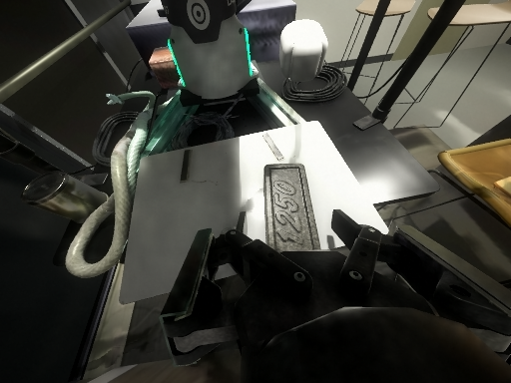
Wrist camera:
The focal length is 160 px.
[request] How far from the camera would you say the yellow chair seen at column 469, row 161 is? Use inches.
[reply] 20
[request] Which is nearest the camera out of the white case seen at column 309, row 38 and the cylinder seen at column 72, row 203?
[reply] cylinder
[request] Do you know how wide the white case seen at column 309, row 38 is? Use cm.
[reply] 11
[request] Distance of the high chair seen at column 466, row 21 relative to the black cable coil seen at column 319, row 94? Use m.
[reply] 1.66
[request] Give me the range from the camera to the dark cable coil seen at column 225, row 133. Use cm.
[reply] 31
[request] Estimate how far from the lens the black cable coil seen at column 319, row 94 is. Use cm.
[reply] 38
